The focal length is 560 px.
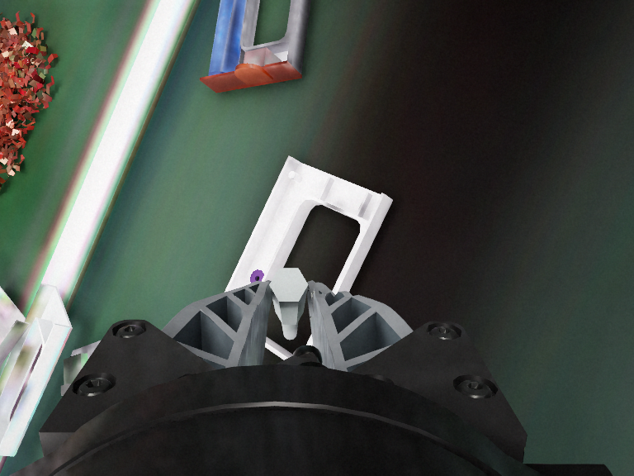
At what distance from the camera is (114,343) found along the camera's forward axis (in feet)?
0.310

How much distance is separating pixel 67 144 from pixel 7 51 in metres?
0.135

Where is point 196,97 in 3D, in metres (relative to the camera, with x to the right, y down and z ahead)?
(-0.080, -0.094, 0.372)

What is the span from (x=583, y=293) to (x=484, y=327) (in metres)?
0.041

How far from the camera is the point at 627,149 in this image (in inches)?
9.25

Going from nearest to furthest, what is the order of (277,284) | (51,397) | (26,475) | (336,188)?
(26,475)
(277,284)
(336,188)
(51,397)

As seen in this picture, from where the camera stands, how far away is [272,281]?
0.144 m

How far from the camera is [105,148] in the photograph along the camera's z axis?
0.405 m

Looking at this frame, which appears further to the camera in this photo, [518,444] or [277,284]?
[277,284]

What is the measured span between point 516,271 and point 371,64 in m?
0.136

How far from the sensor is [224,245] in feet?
1.089

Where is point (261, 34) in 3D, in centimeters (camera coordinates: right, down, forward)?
(-3.5, -12.9, 35.5)

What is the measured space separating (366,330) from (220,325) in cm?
3.1

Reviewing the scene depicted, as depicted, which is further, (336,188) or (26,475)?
(336,188)

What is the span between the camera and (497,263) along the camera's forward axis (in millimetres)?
251

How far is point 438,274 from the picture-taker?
10.35 inches

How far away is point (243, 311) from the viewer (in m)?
0.123
